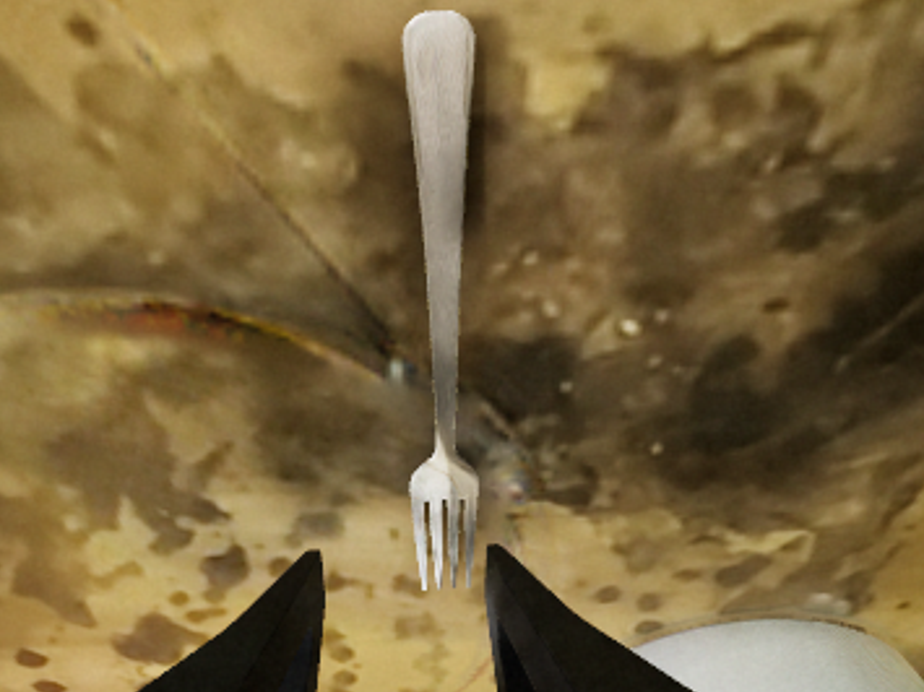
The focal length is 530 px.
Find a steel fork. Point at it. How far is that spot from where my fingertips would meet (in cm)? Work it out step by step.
Where the fingertips would meet: at (404, 572), depth ≈ 11.2 cm
Steel fork: at (435, 115), depth ≈ 12.9 cm
Ahead = object depth - fingertip depth = 12.9 - 11.2 = 1.7 cm
Right of the fingertips ≈ 0.7 cm
Down from the fingertips ≈ -10.4 cm
Distance = √(ahead² + right² + down²) = √(1.7² + 0.7² + (-10.4)²) = 10.6 cm
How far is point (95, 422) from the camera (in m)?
0.178
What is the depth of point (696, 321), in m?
0.164
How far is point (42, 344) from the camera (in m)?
0.163
